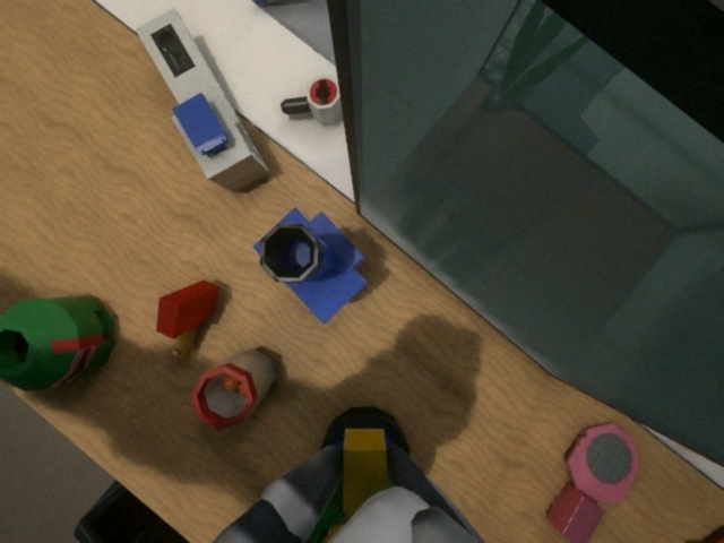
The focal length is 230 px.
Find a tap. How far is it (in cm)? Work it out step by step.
Position in the image: (174, 320)
Edge pixels: (159, 298), (200, 322)
Apparent size = sqrt((200 - 159)^2 + (322 - 298)^2) = 48 px
True size ≈ 3.2 cm
Distance from the camera = focal length * true size / apparent size = 230 * 3.2 / 48 = 15.3 cm
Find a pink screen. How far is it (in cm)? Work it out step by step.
Position in the image: (577, 511)
Edge pixels: (562, 535), (623, 429)
Apparent size = sqrt((623 - 562)^2 + (535 - 429)^2) = 122 px
True size ≈ 8.5 cm
Distance from the camera = focal length * true size / apparent size = 230 * 8.5 / 122 = 16.0 cm
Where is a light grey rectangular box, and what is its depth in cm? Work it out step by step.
Position in the image: (243, 163)
Edge pixels: (149, 21), (244, 187)
Apparent size = sqrt((244 - 149)^2 + (187 - 21)^2) = 191 px
True size ≈ 13.3 cm
Distance from the camera = focal length * true size / apparent size = 230 * 13.3 / 191 = 16.0 cm
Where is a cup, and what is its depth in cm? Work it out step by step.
Position in the image: (260, 375)
Edge pixels: (211, 368), (255, 406)
Apparent size = sqrt((255 - 211)^2 + (406 - 368)^2) = 58 px
True size ≈ 3.7 cm
Distance from the camera = focal length * true size / apparent size = 230 * 3.7 / 58 = 14.7 cm
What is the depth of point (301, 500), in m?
0.083
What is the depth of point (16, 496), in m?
0.925
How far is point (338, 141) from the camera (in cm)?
18.1
